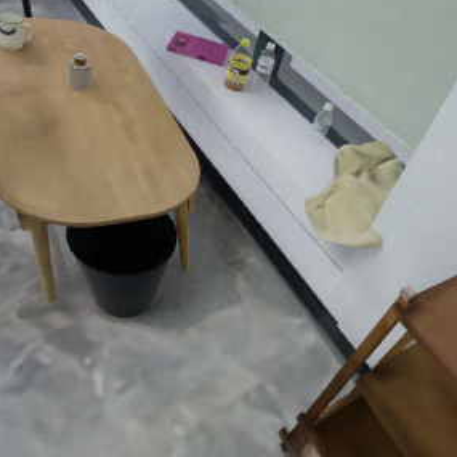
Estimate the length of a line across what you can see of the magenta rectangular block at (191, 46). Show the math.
True size ≈ 25.1 cm
Opposite edges: (170, 40), (227, 56)
Size in pixels = √((227 - 170)² + (56 - 40)²) = 59 px
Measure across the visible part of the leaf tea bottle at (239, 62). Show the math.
True size ≈ 20.8 cm
Opposite edges: (233, 91), (245, 38)
Size in pixels = √((245 - 233)² + (91 - 38)²) = 54 px
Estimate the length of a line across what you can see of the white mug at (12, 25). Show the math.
True size ≈ 12.2 cm
Opposite edges: (10, 11), (17, 49)
Size in pixels = √((17 - 10)² + (49 - 11)²) = 39 px
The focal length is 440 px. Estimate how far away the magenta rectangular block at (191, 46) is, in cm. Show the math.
Distance = focal length × true size / size in pixels = 440 × 25.1 / 59 = 187.2 cm
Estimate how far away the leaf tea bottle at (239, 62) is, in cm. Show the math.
Distance = focal length × true size / size in pixels = 440 × 20.8 / 54 = 169.5 cm
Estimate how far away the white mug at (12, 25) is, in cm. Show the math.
Distance = focal length × true size / size in pixels = 440 × 12.2 / 39 = 137.6 cm
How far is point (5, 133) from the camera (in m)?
1.127
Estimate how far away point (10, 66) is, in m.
1.353
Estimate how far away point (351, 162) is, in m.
1.335
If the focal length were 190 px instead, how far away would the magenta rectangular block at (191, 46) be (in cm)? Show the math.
Distance = focal length × true size / size in pixels = 190 × 25.1 / 59 = 80.8 cm
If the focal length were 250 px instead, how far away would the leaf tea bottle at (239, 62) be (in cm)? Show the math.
Distance = focal length × true size / size in pixels = 250 × 20.8 / 54 = 96.3 cm
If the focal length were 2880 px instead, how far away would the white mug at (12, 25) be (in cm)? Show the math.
Distance = focal length × true size / size in pixels = 2880 × 12.2 / 39 = 900.9 cm
